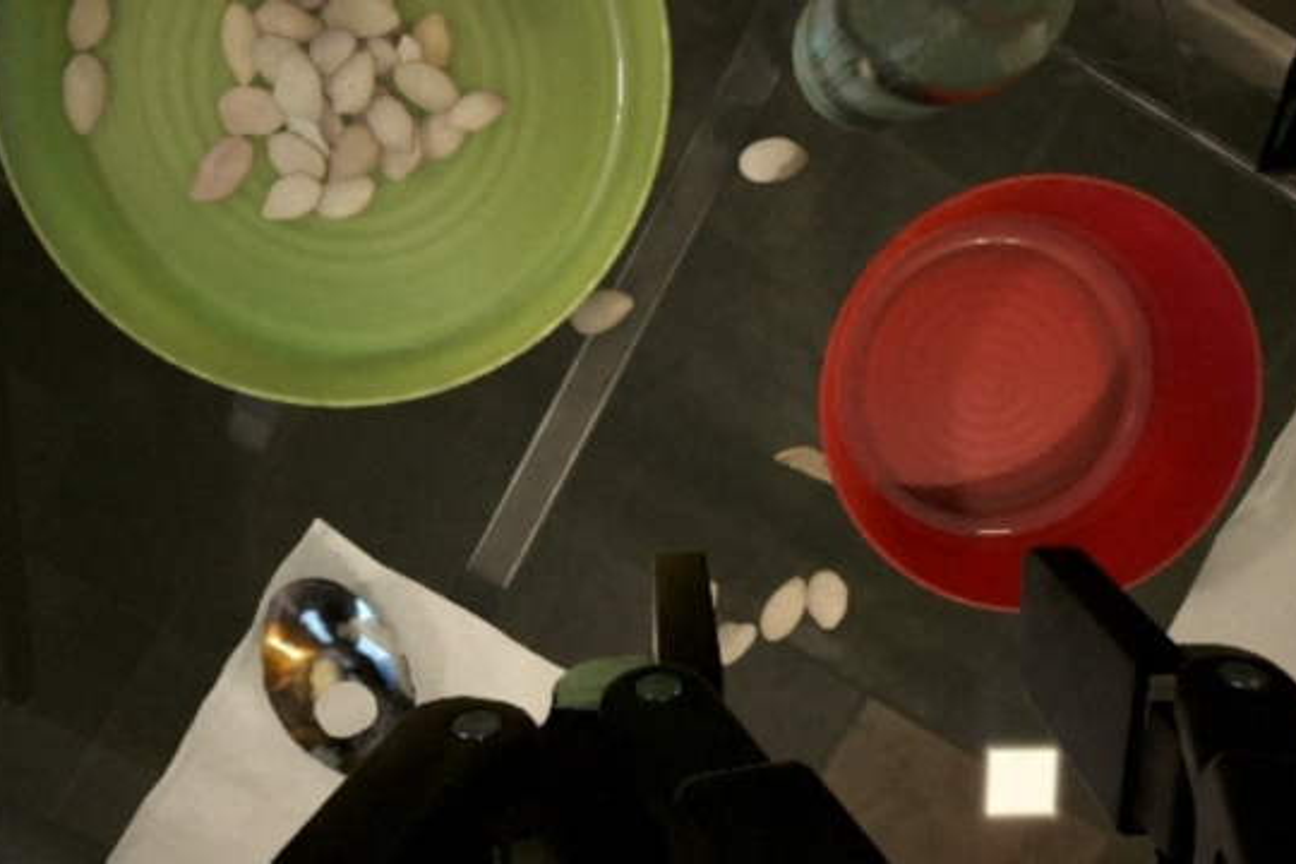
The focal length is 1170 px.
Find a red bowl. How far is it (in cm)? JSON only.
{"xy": [932, 397], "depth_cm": 35.9}
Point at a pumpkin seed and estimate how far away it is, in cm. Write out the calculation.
Pixel: (361, 68)
Endpoints: (333, 108), (374, 60)
Apparent span = √((374 − 333)² + (108 − 60)²) = 63 px
True span ≈ 1.8 cm
Distance from the camera = focal length × true span / apparent span = 1170 × 1.8 / 63 = 33.4 cm
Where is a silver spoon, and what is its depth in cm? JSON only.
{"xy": [320, 615], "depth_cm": 34.9}
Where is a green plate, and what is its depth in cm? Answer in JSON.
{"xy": [565, 157], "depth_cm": 34.2}
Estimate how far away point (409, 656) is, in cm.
36.5
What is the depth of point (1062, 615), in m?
0.15
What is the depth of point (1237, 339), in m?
0.32
